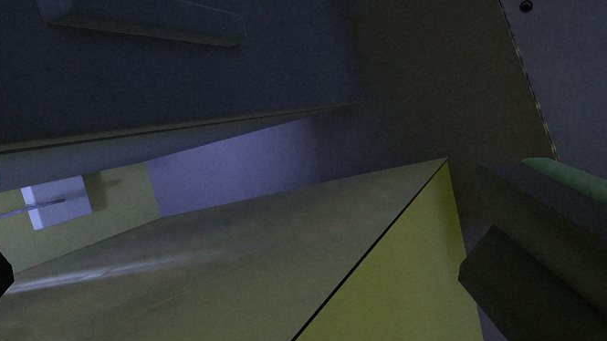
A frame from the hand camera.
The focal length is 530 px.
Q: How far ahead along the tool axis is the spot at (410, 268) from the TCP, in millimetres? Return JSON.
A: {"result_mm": 349}
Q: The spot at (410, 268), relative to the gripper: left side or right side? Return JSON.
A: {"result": "right"}
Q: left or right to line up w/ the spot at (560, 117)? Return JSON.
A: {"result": "right"}
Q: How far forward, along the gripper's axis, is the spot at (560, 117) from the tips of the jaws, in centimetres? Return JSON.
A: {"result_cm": 34.6}
